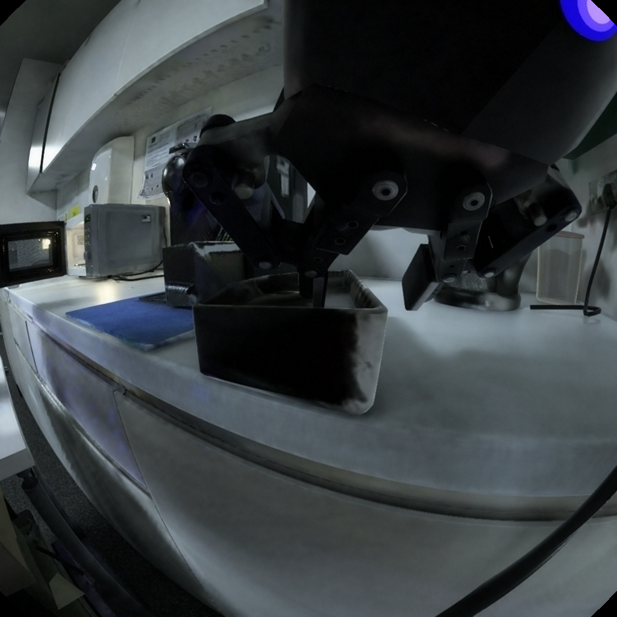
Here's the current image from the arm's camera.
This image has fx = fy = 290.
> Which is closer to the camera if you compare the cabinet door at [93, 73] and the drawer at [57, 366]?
the drawer
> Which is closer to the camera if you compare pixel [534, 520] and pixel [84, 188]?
pixel [534, 520]
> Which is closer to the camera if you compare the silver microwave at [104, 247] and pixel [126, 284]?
pixel [126, 284]
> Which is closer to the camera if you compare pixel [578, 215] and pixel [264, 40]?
pixel [578, 215]
